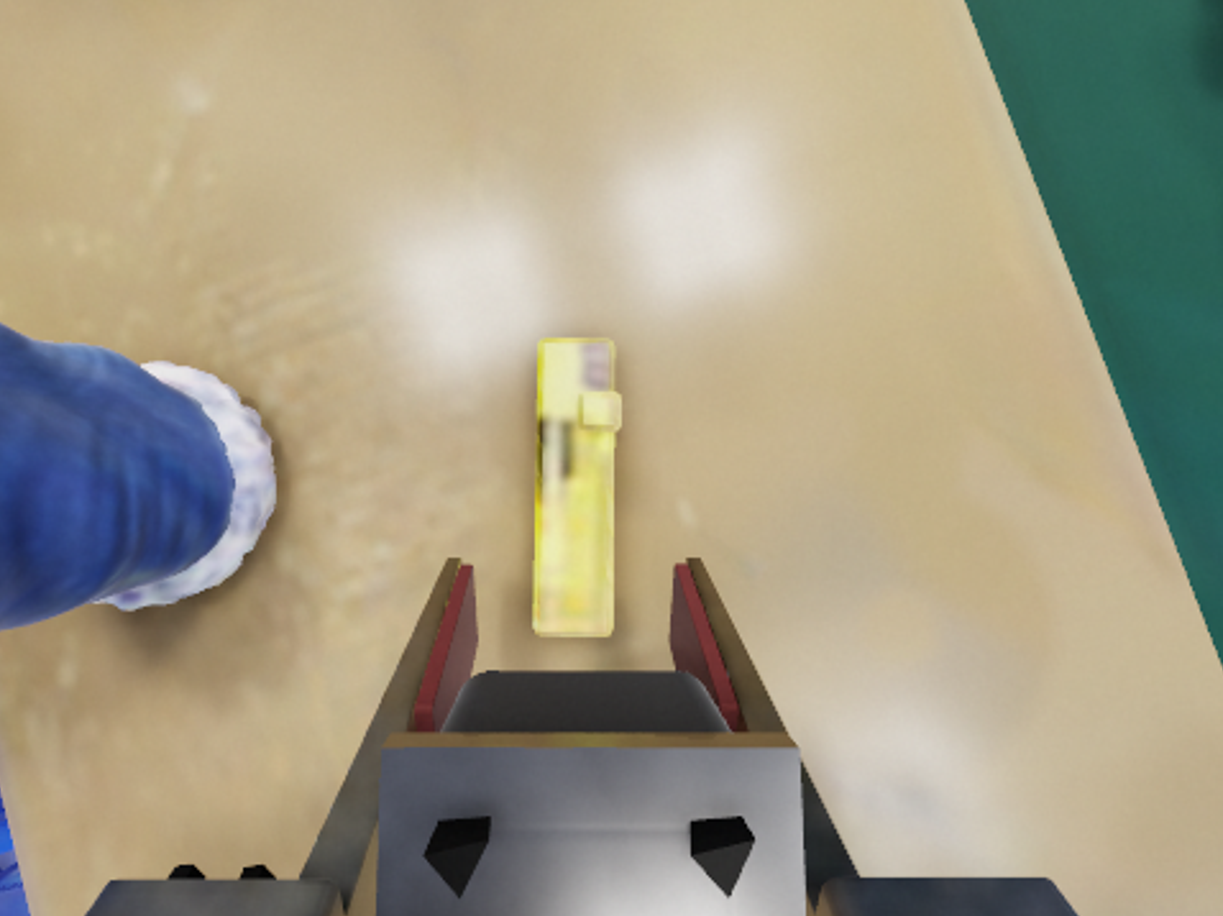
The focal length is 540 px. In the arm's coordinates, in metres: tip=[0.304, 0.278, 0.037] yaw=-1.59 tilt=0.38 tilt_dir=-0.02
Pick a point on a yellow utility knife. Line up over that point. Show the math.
Yellow utility knife: pixel (584, 454)
Spot straight below the gripper: (572, 571)
Gap right in the image ≈ 0.003 m
Gap up in the image ≈ 0.035 m
Image right, in the arm's axes = (cos(yaw), sin(yaw)) = (cos(-1.59), sin(-1.59)) = (-0.019, -1.000)
Image up, in the arm's axes = (-sin(yaw), cos(yaw)) = (1.000, -0.019)
Move = gap right × image right + gap up × image up = 0.003 × (-0.019, -1.000) + 0.035 × (1.000, -0.019) = (0.035, -0.004) m
New position = tip + move = (0.304, 0.278) + (0.035, -0.004) = (0.339, 0.274) m
Length of the move = √(0.035² + (-0.004)²) = 0.035 m
Already lined up (within 0.02 m)? 0.035 ≥ 0.02, so no
